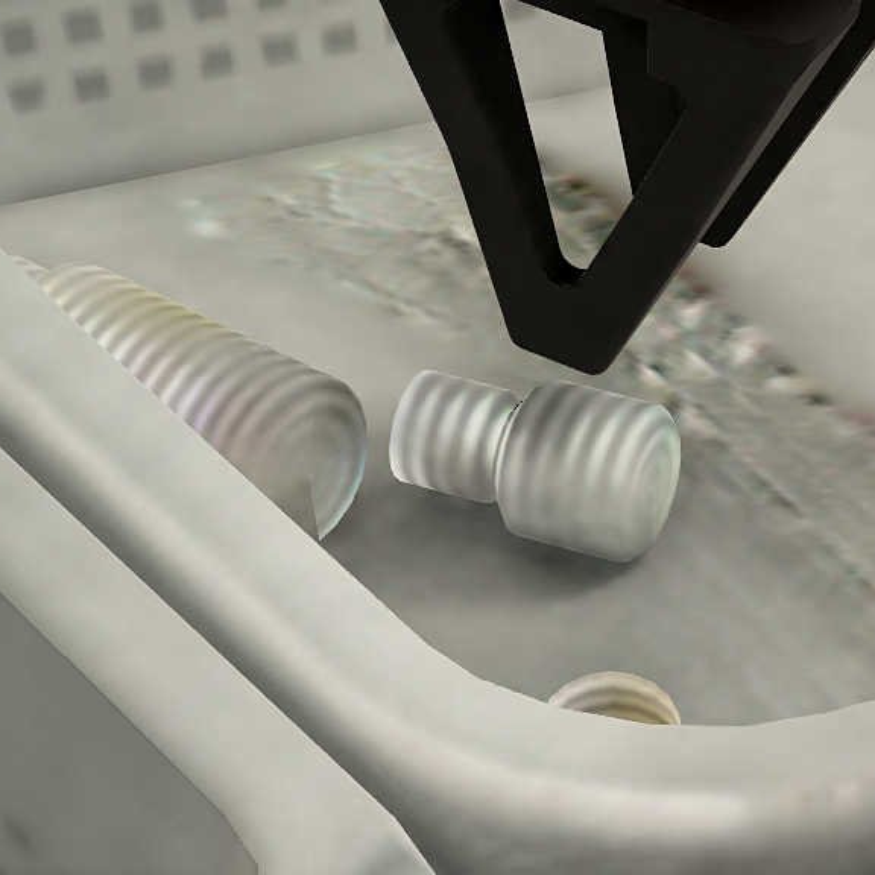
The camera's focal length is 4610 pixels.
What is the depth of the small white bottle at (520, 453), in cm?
68.4
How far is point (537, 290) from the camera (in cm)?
64.1
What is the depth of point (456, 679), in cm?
46.2
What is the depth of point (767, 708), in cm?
64.7
